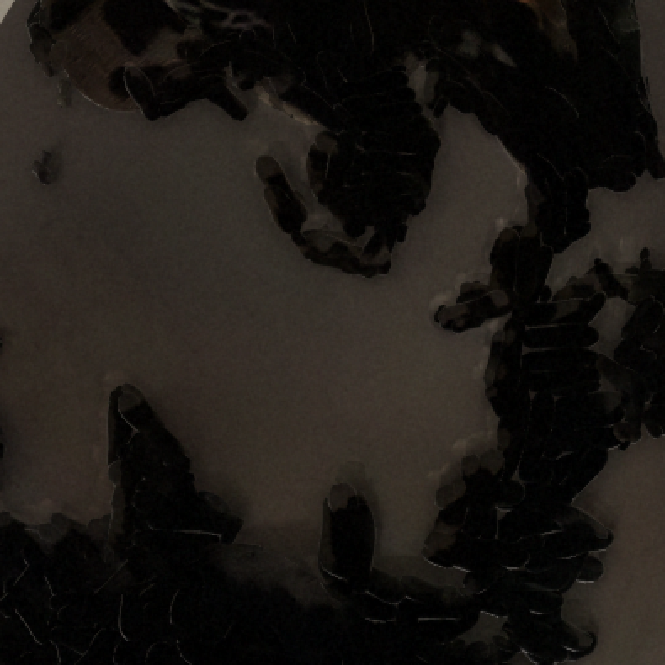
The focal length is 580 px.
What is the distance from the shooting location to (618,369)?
0.422m

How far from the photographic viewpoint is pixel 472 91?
18.06 inches

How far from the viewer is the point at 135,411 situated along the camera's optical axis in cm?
40.2

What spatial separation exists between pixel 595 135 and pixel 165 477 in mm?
441

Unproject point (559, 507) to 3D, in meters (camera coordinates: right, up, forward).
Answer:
(0.168, -0.132, 0.401)

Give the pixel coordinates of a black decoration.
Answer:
(561, 332)

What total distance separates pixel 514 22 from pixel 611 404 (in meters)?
0.344

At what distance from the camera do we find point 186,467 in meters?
0.399

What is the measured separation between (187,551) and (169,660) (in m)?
0.081

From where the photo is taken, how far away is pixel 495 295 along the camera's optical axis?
1.408 ft

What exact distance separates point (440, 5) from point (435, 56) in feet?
0.184

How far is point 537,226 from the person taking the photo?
1.450ft

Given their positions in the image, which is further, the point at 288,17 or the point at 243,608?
the point at 288,17

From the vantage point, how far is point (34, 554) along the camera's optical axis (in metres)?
0.377

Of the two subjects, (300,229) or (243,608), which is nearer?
(243,608)

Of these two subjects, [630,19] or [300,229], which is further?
[630,19]

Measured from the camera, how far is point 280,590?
1.241 ft

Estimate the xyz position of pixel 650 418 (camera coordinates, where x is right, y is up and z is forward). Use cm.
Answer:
(25.2, -7.6, 41.7)
